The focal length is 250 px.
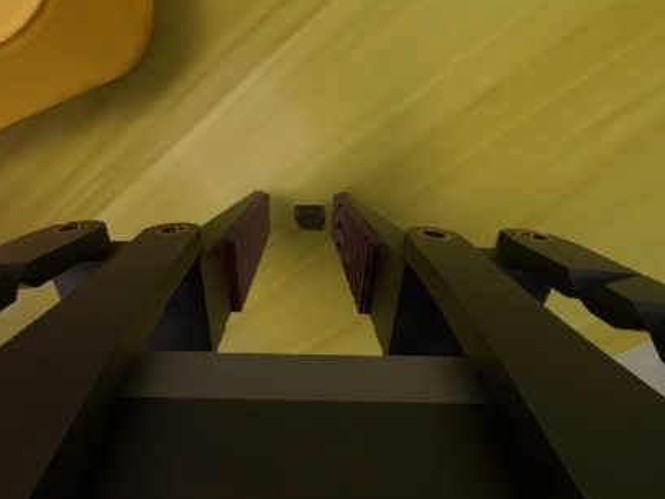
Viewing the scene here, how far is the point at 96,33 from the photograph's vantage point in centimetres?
7.9

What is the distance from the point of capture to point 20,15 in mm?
58

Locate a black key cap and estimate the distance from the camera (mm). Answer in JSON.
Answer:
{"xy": [307, 214], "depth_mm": 140}

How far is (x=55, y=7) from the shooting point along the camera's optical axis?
62mm

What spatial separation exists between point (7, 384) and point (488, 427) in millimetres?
35

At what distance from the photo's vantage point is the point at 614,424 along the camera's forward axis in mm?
18

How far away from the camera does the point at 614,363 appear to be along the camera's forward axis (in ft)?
0.076

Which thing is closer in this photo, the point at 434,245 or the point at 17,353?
the point at 17,353

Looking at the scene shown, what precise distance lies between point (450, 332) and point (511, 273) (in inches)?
0.62

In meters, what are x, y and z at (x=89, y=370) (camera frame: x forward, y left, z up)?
(0.015, 0.018, -0.009)

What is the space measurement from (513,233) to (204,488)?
6.4 centimetres

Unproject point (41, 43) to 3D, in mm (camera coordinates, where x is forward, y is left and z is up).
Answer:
(67, 99, 69)

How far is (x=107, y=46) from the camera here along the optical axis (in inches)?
3.44

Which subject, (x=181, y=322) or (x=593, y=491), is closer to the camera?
(x=593, y=491)

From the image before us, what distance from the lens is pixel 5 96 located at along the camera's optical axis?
8.2cm

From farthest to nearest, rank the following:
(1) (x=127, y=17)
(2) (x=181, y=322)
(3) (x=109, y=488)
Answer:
(1) (x=127, y=17) > (2) (x=181, y=322) > (3) (x=109, y=488)

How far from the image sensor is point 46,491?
1.0 centimetres
